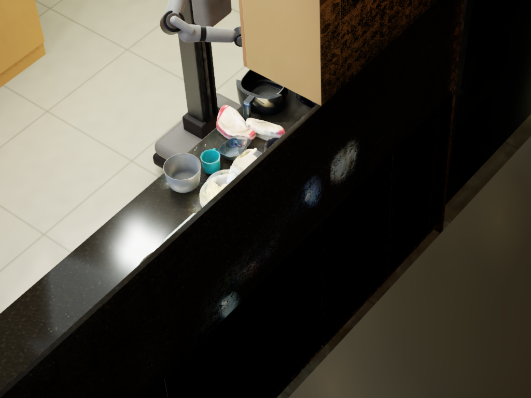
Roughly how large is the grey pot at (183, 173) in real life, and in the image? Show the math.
Physical size ~ 15.5 cm
Opposite edges: (182, 153), (182, 192)
Size in the image = 192 - 153 = 39 px
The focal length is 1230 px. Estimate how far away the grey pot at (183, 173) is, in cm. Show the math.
Depth = focal length * physical size / size in the image = 1230 * 15.5 / 39 = 488.8 cm
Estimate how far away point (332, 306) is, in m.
5.042
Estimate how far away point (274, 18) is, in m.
4.037
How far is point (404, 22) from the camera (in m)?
4.438
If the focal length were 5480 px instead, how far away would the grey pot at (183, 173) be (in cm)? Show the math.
Depth = focal length * physical size / size in the image = 5480 * 15.5 / 39 = 2177.9 cm
